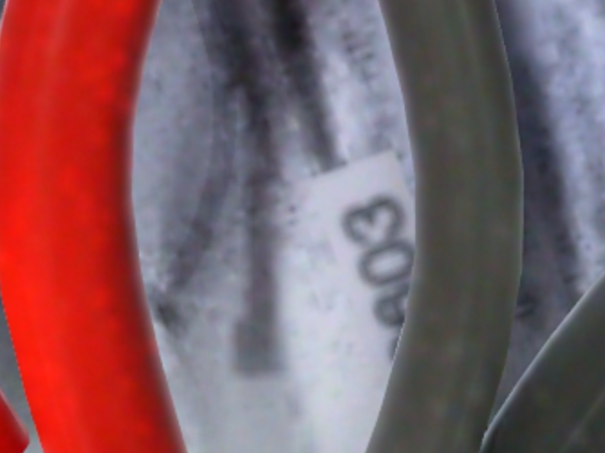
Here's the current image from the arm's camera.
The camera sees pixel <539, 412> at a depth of 10 centimetres.
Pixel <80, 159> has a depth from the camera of 9 centimetres.
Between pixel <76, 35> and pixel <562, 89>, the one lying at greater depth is pixel <562, 89>.
